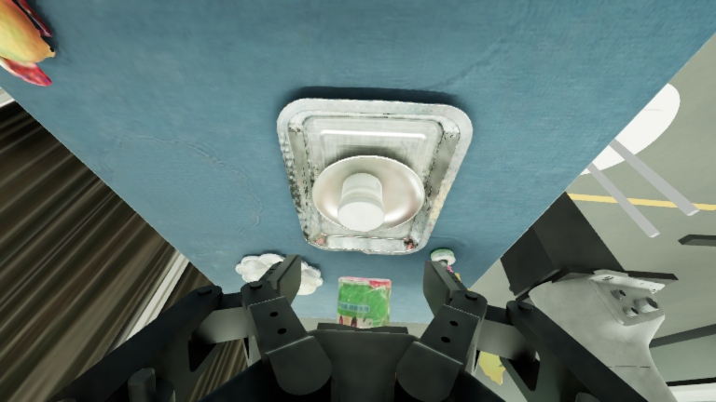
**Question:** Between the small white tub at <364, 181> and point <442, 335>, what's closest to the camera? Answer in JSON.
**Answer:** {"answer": "point <442, 335>"}

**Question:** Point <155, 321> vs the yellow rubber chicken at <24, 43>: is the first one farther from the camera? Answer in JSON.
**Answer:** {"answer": false}

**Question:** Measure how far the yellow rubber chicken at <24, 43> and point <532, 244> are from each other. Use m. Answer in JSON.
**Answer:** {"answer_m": 0.733}

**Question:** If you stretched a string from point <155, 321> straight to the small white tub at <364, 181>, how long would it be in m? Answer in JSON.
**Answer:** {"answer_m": 0.213}

